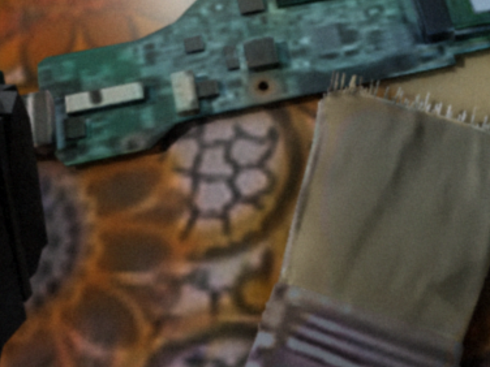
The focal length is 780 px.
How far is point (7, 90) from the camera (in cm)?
8.8
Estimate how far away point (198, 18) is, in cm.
19.4
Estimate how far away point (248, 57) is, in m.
0.185
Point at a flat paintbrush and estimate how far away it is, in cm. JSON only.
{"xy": [378, 229], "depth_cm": 15.6}
